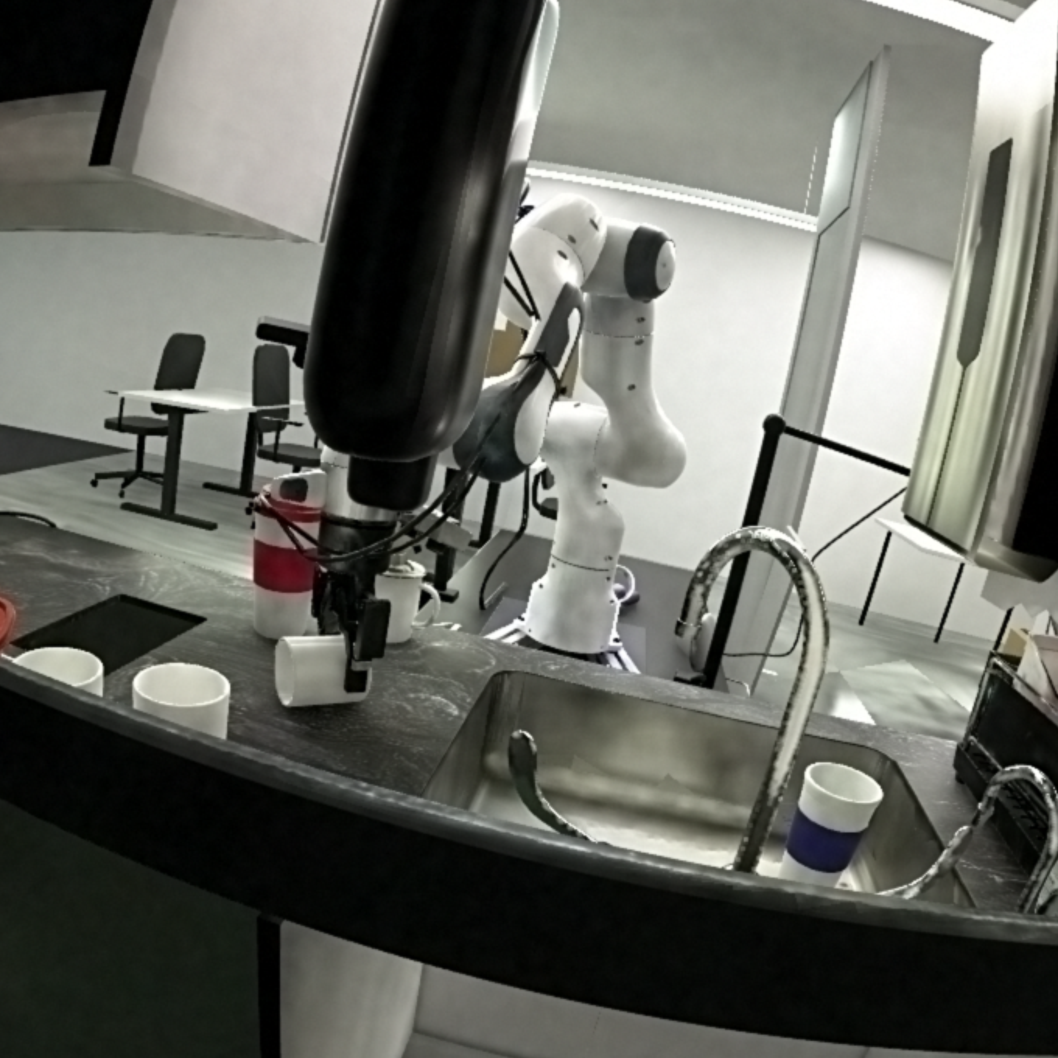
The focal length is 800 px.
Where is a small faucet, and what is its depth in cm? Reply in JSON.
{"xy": [1038, 778], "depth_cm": 53.0}
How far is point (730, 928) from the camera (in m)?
0.434
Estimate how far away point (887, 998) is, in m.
0.434
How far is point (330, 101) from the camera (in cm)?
61.2
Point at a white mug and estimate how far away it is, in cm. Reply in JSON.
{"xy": [319, 671], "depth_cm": 74.9}
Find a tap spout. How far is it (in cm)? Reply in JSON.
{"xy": [744, 861], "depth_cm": 51.7}
